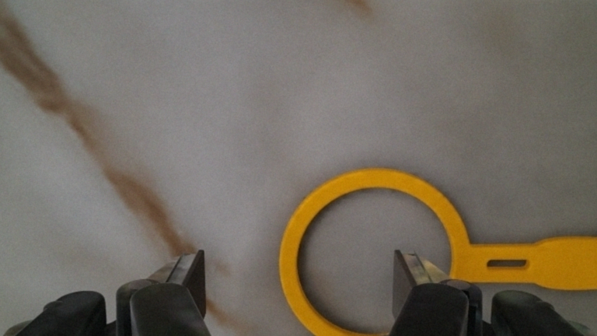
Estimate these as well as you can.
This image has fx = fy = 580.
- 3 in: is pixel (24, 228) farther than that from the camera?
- yes
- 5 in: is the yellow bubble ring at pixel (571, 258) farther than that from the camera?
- yes
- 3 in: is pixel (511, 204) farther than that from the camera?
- yes
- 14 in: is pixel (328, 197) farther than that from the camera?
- no
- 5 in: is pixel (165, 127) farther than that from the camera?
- yes
